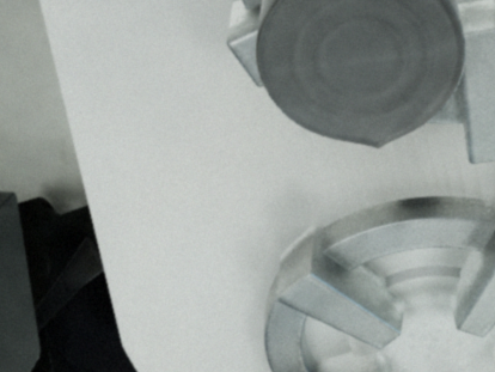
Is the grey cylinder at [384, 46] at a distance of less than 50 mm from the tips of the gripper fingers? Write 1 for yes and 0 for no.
0
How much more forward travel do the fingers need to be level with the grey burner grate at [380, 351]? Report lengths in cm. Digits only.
21.1
